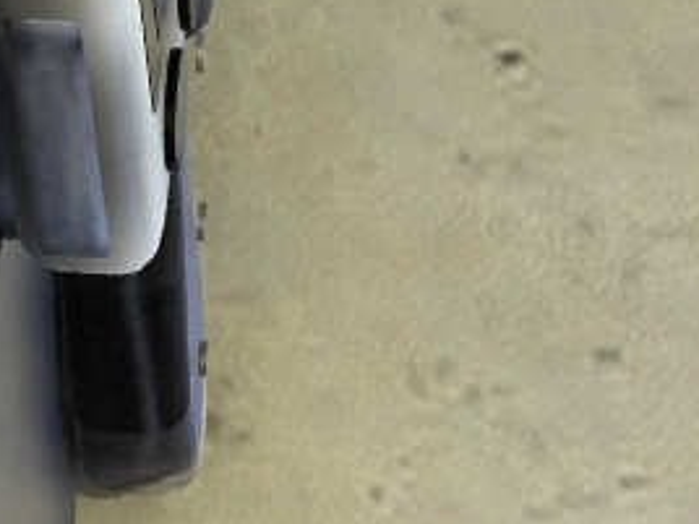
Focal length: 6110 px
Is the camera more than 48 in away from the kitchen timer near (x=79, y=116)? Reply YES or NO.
NO
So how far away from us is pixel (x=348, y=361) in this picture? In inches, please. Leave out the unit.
31.6
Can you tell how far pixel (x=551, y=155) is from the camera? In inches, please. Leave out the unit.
32.1
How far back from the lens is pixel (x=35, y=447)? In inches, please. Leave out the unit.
27.9
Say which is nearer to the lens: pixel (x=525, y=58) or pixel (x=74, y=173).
pixel (x=74, y=173)
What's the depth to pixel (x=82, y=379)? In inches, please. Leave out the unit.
29.4
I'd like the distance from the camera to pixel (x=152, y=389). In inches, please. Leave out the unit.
29.4
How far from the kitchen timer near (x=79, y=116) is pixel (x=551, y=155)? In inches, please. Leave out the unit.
11.8
